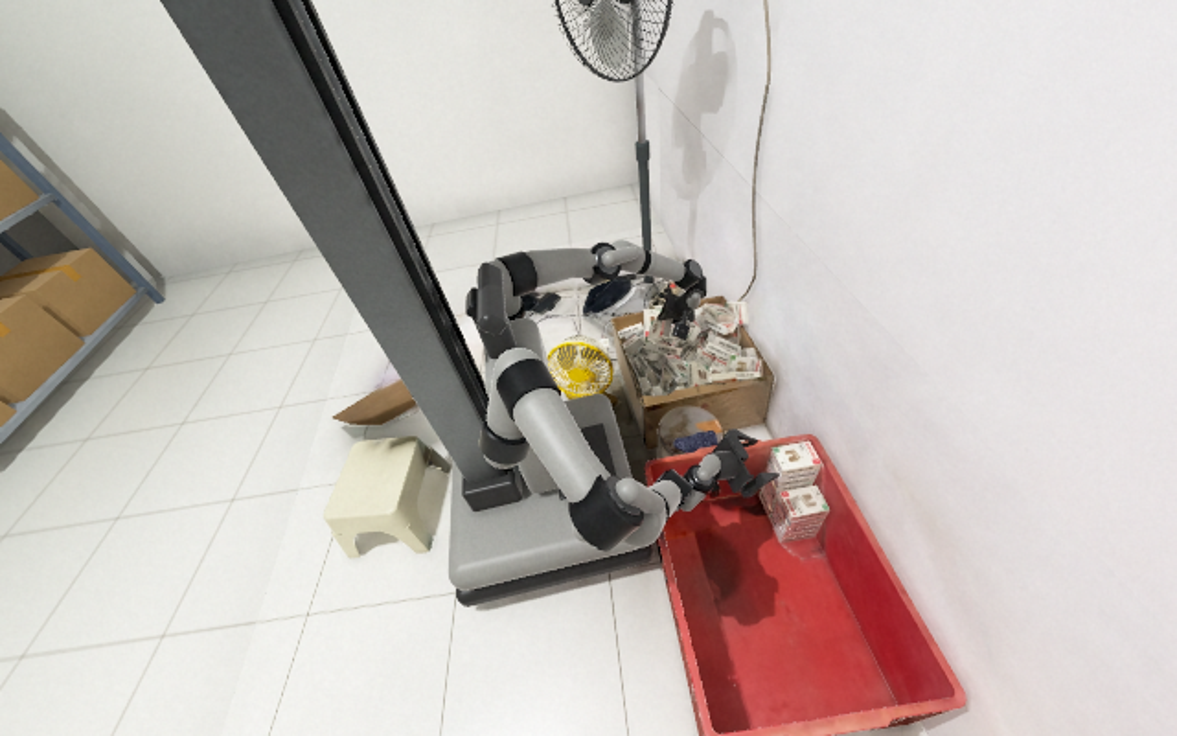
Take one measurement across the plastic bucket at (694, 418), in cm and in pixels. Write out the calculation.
Real size ~ 16.3 cm
Opposite edges: (658, 435), (718, 423)
Apparent size = sqrt((718 - 658)**2 + (435 - 423)**2) = 61 px
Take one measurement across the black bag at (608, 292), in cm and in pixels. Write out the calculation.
Real size ~ 22.1 cm
Opposite edges: (583, 306), (630, 282)
Apparent size = sqrt((630 - 583)**2 + (306 - 282)**2) = 53 px
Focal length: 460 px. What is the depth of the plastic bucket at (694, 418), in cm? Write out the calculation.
Depth = focal length * real size / apparent size = 460 * 16.3 / 61 = 122.9 cm
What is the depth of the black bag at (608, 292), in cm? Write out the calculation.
Depth = focal length * real size / apparent size = 460 * 22.1 / 53 = 191.8 cm
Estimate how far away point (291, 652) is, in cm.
114.9
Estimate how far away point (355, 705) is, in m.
1.048
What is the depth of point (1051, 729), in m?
0.604
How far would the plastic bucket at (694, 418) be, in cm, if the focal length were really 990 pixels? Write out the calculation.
Depth = focal length * real size / apparent size = 990 * 16.3 / 61 = 264.5 cm
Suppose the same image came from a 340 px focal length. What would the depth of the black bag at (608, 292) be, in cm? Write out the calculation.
Depth = focal length * real size / apparent size = 340 * 22.1 / 53 = 141.8 cm
